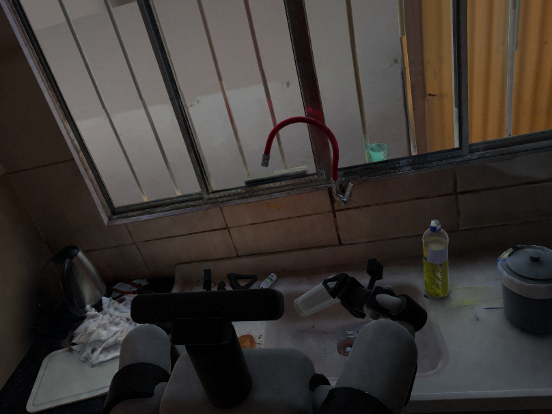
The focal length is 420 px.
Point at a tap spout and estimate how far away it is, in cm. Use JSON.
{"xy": [277, 128], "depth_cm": 115.3}
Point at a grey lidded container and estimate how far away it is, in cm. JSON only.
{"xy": [535, 300], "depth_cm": 91.6}
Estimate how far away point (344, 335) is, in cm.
122.7
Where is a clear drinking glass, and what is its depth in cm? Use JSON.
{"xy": [313, 300], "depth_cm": 111.4}
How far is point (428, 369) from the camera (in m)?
1.059
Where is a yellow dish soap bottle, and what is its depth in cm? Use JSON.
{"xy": [440, 255], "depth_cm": 106.7}
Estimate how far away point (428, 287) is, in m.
1.137
